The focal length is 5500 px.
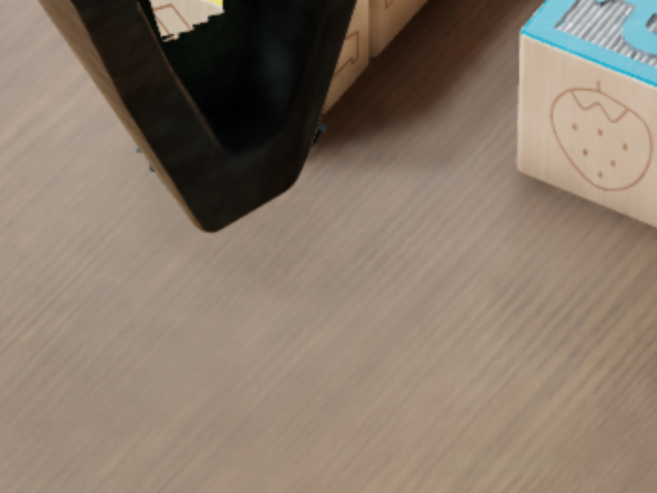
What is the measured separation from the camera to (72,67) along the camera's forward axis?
0.90 meters

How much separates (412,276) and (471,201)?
2.0 centimetres

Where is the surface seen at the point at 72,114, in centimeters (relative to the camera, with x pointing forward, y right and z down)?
(89.2, -4.2, -2.1)

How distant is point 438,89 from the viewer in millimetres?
896

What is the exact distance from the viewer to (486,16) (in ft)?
2.98

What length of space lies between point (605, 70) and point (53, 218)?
9.2 cm

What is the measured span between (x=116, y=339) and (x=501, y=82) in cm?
8.5

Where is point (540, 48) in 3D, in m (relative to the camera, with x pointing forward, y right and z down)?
(0.861, 0.033, -0.031)

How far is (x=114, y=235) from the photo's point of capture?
0.87 m

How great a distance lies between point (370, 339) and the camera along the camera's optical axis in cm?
85.5

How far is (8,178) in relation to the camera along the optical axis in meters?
0.88

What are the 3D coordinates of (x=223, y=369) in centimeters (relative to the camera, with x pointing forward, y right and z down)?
(85.0, -1.6, 1.9)

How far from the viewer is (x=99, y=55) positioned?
2.109ft

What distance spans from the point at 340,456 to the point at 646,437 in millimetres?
47

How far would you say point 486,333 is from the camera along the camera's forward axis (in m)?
0.86

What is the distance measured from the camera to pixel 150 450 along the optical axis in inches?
32.99

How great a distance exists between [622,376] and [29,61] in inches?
4.70

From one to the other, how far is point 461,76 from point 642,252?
0.05m
